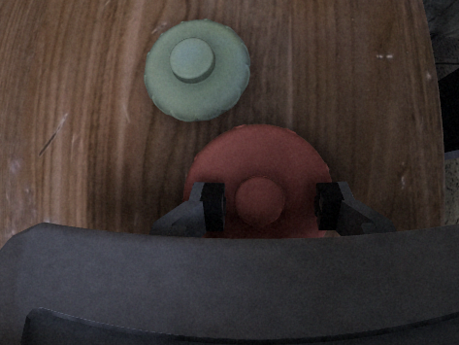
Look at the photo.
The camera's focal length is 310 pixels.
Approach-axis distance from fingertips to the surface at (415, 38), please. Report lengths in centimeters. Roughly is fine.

9 cm in the pointing direction.

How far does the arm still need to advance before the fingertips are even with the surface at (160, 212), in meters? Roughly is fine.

About 0.02 m, forward only.

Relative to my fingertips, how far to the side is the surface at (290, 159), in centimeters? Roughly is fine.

Close to 1 cm right.

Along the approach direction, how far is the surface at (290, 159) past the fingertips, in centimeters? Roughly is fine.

About 2 cm along the axis.

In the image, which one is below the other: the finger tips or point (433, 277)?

Point (433, 277) appears below the finger tips in the image.

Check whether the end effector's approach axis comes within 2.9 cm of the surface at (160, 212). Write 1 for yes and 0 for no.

0

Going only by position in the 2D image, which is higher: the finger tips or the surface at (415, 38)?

In the 2D image, the surface at (415, 38) appears higher than the finger tips.

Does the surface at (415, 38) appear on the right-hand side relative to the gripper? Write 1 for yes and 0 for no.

1

